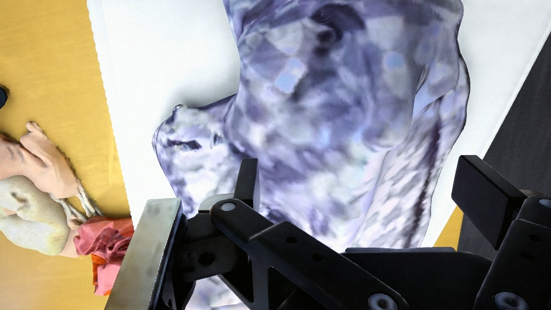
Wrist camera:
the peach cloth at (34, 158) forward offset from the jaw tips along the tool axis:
10 inches
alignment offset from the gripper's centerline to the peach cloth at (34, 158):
13 inches to the left / 4 inches down
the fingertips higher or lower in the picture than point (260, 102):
Lower
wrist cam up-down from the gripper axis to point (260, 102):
1 inch up
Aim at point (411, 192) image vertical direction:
Down
